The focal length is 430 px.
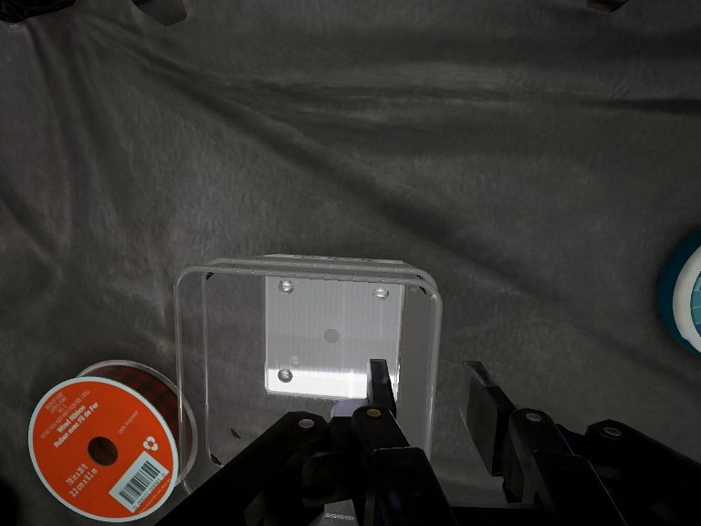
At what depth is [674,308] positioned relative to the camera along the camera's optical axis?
0.724 feet

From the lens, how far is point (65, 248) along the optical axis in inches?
10.74

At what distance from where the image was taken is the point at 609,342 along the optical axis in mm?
243

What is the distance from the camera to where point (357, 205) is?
0.801 feet

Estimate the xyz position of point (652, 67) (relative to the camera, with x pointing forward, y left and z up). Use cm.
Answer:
(21.1, -14.8, 9.6)

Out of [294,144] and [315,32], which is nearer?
[315,32]

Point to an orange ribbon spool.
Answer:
(98,473)

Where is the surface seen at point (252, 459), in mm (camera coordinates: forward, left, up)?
(97, 22, -44)

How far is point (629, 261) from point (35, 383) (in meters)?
0.38

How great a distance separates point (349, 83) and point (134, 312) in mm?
194

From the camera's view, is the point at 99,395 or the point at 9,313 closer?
the point at 99,395

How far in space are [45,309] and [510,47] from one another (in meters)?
0.32

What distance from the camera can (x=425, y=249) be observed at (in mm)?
246

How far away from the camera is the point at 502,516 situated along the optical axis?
0.09 metres

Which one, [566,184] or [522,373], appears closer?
[566,184]

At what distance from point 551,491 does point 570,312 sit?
0.587 feet

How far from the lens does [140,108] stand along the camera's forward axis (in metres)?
0.25

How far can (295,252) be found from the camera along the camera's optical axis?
257 mm
